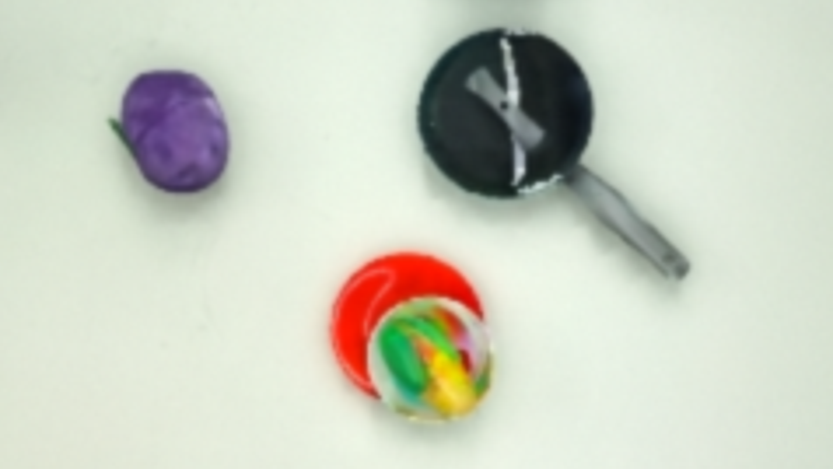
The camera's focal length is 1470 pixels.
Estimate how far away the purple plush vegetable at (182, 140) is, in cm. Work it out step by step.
Real size ≈ 8.5 cm
Edges: (140, 75), (210, 184)
Size in the image = √((210 - 140)² + (184 - 75)²) = 130 px
Depth = focal length · real size / size in the image = 1470 · 8.5 / 130 = 96.1 cm
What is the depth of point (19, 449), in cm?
99.1
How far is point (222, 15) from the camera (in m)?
1.017
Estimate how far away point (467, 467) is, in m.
0.960
